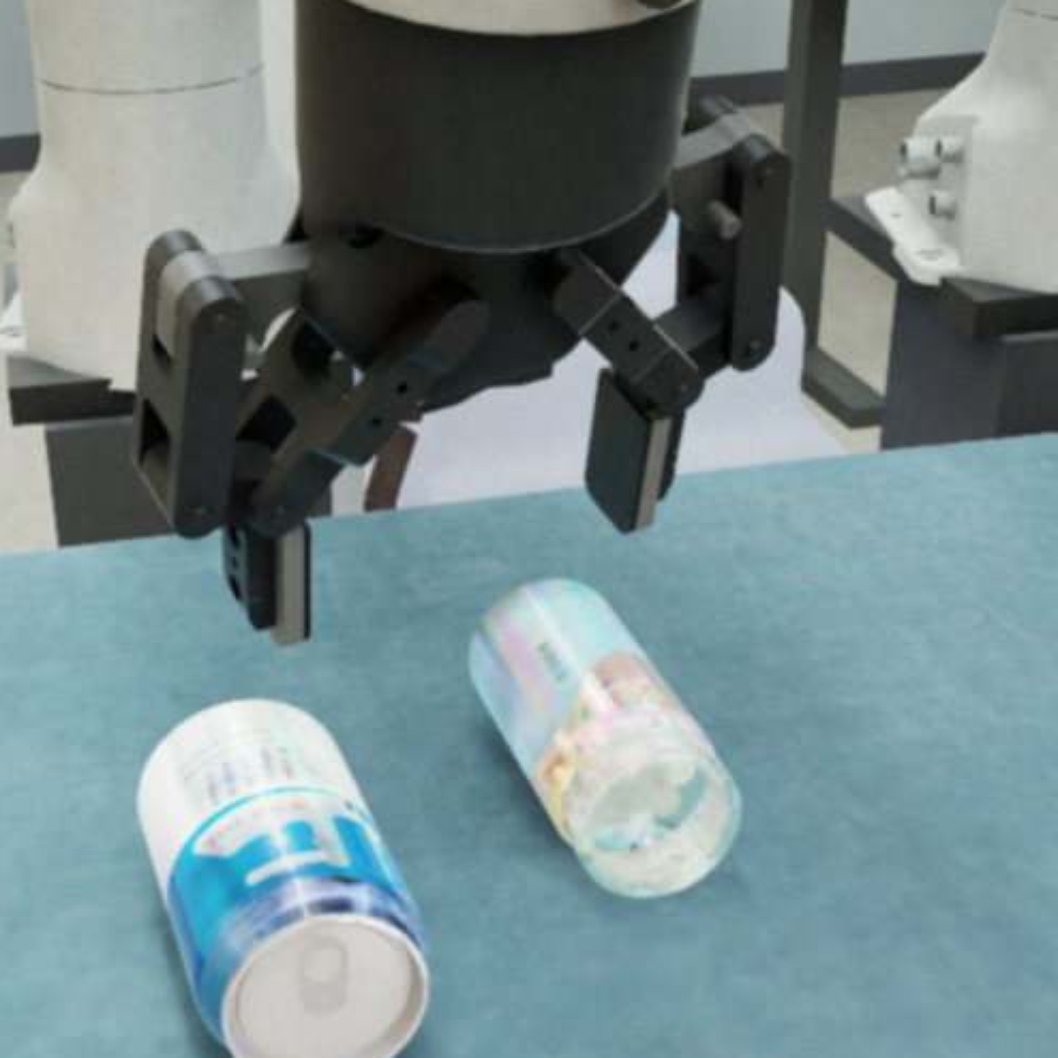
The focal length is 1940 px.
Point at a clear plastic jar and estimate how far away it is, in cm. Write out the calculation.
Location: (534, 654)
Opposite edges: (507, 741), (642, 649)
Size in pixels = √((642 − 507)² + (741 − 649)²) = 163 px
Real size ≈ 5.3 cm
Distance = focal length × real size / size in pixels = 1940 × 5.3 / 163 = 63.1 cm
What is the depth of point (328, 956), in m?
0.50
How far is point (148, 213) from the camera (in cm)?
91.8
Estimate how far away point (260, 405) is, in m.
0.41
